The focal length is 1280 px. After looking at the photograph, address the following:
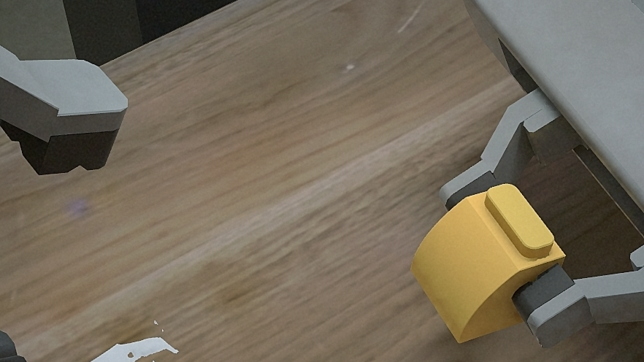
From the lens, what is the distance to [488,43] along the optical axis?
455 millimetres

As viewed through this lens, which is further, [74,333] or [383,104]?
[383,104]

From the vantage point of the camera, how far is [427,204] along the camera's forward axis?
1.622 feet

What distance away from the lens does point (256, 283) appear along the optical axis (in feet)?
1.550

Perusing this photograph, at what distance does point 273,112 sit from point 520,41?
0.461ft

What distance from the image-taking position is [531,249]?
1.236 feet

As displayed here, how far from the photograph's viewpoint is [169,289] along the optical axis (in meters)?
0.472

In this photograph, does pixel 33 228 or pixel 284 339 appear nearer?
pixel 284 339

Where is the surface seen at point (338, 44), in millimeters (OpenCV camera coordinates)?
(7, -59, 552)

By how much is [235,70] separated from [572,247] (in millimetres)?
162

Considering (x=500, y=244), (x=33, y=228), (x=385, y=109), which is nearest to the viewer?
(x=500, y=244)

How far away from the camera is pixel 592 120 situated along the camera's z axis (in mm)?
393

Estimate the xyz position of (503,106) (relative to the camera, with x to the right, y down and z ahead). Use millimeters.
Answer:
(75, -31, 527)

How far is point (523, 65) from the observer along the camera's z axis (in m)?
0.417

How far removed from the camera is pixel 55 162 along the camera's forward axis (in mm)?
244

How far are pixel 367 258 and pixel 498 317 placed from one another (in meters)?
0.097

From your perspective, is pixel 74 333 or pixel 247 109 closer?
pixel 74 333

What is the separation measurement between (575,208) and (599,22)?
0.335ft

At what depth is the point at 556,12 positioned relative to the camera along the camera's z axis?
418 millimetres

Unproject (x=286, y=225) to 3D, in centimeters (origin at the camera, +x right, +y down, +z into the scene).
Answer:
(-1.4, 1.7, 49.0)

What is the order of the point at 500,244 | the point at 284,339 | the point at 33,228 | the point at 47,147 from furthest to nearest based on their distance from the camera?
the point at 33,228
the point at 284,339
the point at 500,244
the point at 47,147

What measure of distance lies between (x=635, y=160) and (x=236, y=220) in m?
0.169

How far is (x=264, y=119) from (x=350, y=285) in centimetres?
9.0
